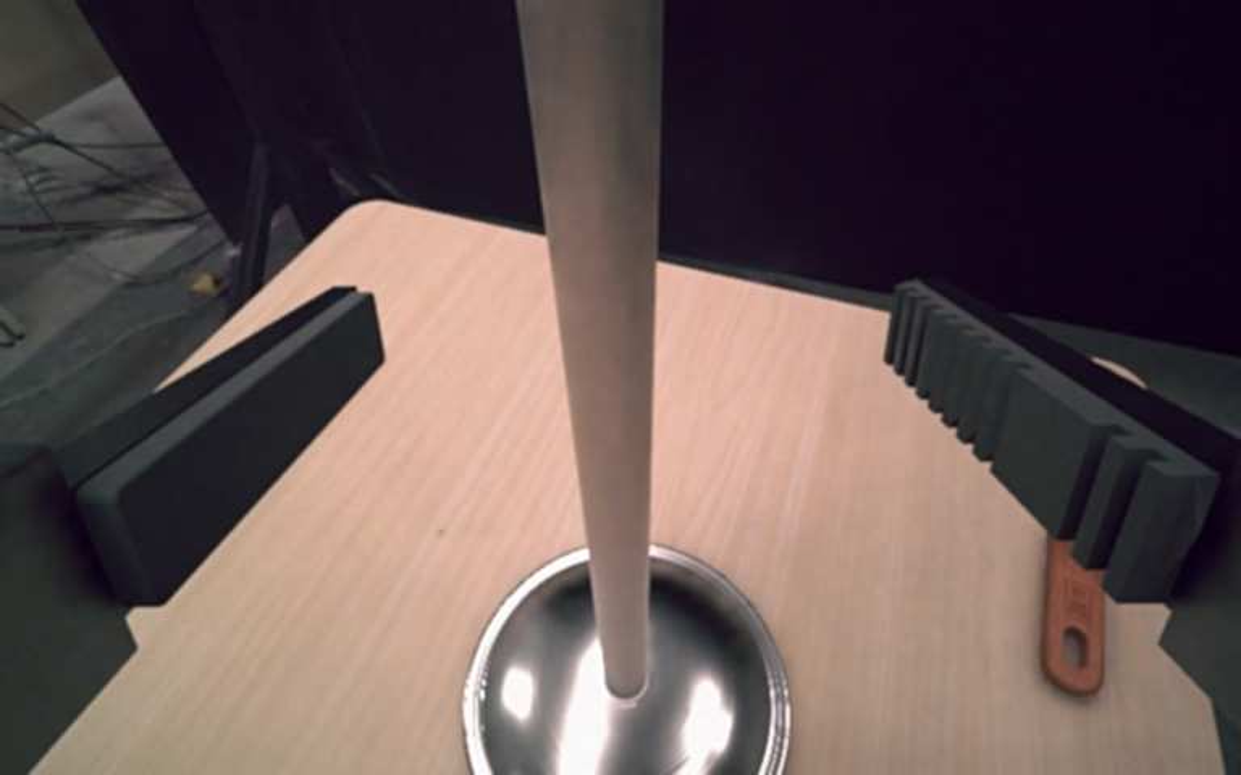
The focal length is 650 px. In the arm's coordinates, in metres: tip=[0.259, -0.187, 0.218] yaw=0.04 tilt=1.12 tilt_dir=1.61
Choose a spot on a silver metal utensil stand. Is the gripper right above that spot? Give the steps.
Silver metal utensil stand: at (681, 687)
Going straight down, the gripper lands at: (633, 715)
Error right in the image ≈ 0.020 m
Error up in the image ≈ 0.011 m
Image right, in the arm's axes = (cos(yaw), sin(yaw)) = (cos(0.04), sin(0.04)) = (0.999, 0.040)
Image up, in the arm's axes = (-sin(yaw), cos(yaw)) = (-0.040, 0.999)
Move = error right × image right + error up × image up = 0.020 × (0.999, 0.040) + 0.011 × (-0.040, 0.999) = (0.020, 0.012) m
Target = tip + move = (0.259, -0.187) + (0.020, 0.012) = (0.279, -0.175) m
Distance to move = √(0.020² + 0.012²) = 0.023 m
Lined up (within 0.02 m)? 0.023 ≥ 0.02, so no
